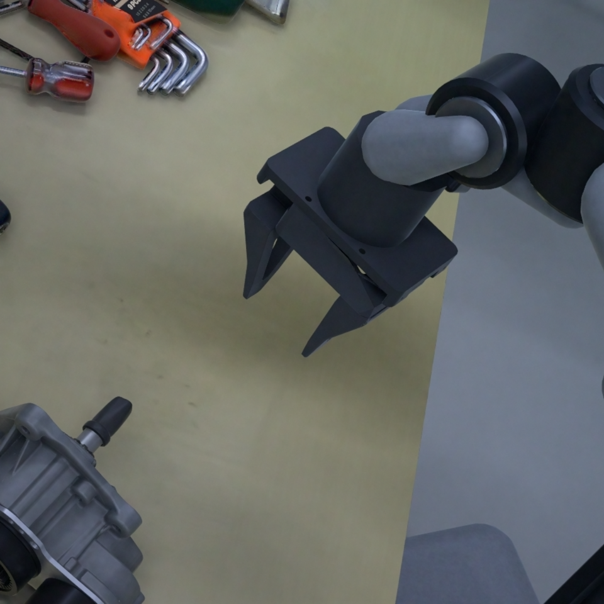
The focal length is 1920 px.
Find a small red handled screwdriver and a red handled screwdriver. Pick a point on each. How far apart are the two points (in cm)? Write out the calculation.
Small red handled screwdriver: pixel (77, 78), depth ≈ 129.0 cm
Red handled screwdriver: pixel (70, 19), depth ≈ 132.3 cm
Gap in the image plane ≈ 4.6 cm
Depth gap = 132.3 - 129.0 = 3.3 cm
Total distance = √(gap in the image plane² + depth gap²) = √(4.6² + 3.3²) = 5.7 cm
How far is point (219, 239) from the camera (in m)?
1.292
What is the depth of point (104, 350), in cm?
120.5
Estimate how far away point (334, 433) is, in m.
1.239
